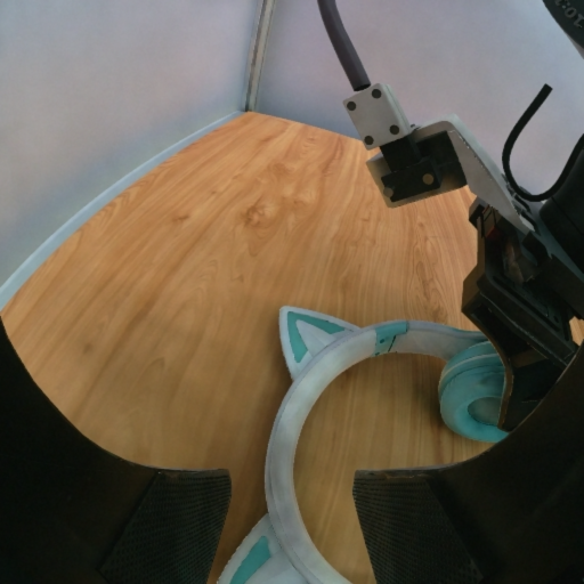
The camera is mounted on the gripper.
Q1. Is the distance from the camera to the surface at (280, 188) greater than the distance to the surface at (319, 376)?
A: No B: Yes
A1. B

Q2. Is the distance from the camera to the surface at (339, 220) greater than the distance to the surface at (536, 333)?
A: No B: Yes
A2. B

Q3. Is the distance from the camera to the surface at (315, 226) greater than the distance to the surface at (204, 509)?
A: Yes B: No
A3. A

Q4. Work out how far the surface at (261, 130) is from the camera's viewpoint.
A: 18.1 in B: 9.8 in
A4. A

